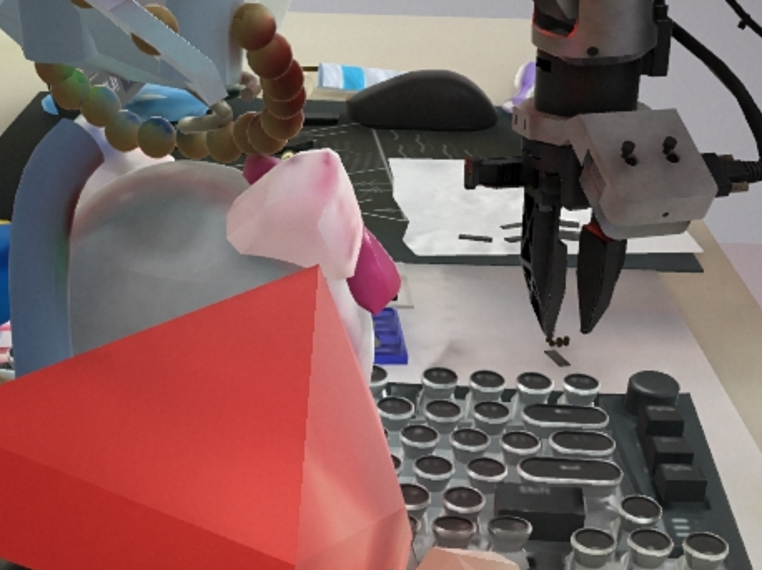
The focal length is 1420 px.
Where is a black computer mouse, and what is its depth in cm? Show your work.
Position in the image: (395, 93)
Endpoints: (351, 98), (487, 98)
Span in the image = 487 − 351 = 136 px
Real span ≈ 11.0 cm
Distance = focal length × real span ÷ span in the image = 1420 × 11.0 ÷ 136 = 114.9 cm
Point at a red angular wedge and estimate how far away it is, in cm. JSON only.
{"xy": [147, 501], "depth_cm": 19.6}
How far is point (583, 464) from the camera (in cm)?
53.9
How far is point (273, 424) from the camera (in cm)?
23.6
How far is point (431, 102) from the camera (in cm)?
112.6
